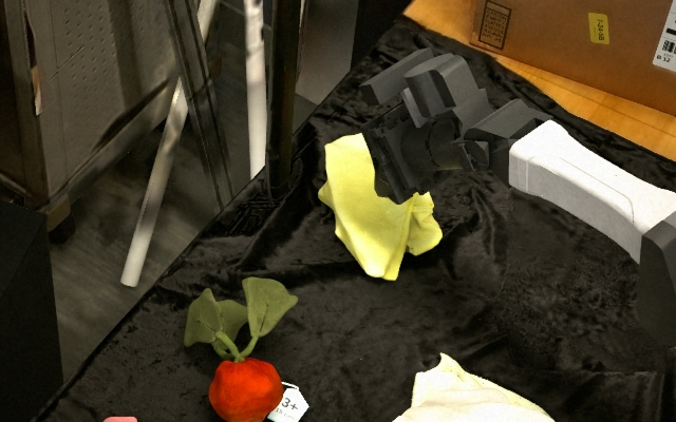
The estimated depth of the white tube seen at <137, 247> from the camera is 2.85 metres.
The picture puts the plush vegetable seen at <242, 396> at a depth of 1.62 metres.
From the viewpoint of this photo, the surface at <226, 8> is 3.24 metres away.
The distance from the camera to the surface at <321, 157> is 1.93 metres.
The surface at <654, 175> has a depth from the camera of 1.95 metres.
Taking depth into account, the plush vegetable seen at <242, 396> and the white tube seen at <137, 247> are 1.27 metres apart.
